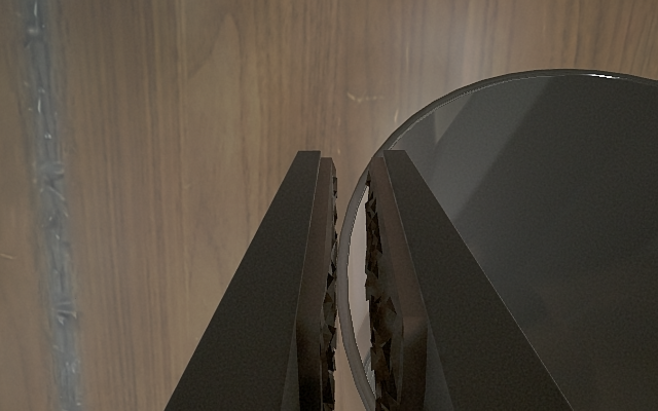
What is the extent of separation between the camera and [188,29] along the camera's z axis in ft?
0.743

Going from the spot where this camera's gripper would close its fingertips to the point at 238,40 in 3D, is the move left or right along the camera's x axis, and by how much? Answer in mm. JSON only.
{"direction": "left", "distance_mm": 52}

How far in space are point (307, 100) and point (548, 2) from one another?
0.429 ft

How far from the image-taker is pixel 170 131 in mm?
238

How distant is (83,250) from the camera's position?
254 mm

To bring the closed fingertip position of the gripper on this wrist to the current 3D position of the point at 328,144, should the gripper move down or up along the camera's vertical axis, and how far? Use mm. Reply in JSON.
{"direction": "up", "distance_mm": 36}

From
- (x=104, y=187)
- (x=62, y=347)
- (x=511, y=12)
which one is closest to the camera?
(x=511, y=12)

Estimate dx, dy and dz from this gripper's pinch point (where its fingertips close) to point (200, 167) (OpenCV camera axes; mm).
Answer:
(-75, -23, 161)

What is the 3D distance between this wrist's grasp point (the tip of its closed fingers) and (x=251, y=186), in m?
0.170

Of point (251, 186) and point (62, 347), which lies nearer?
point (251, 186)

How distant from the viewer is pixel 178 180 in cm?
24.4

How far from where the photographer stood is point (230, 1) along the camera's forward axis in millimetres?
223

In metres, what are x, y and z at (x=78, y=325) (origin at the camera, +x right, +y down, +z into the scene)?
(-0.152, 0.073, 0.265)

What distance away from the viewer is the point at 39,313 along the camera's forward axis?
26.4 cm

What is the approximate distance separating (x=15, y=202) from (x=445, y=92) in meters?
0.248

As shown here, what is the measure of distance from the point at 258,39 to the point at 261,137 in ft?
0.165

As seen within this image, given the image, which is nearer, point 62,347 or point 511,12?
point 511,12

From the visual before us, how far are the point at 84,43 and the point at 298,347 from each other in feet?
0.820

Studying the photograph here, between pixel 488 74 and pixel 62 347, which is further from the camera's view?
pixel 62 347

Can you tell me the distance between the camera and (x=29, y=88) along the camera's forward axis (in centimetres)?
23.5

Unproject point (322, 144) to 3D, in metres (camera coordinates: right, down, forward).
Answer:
(-0.004, -0.033, 0.238)

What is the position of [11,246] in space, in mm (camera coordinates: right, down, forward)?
(-186, 24, 255)

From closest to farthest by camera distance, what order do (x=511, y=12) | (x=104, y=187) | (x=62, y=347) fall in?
1. (x=511, y=12)
2. (x=104, y=187)
3. (x=62, y=347)

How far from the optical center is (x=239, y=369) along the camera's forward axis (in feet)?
0.099

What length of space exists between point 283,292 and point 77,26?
24.9cm

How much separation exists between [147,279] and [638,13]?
0.987ft

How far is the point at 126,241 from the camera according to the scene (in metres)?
0.253
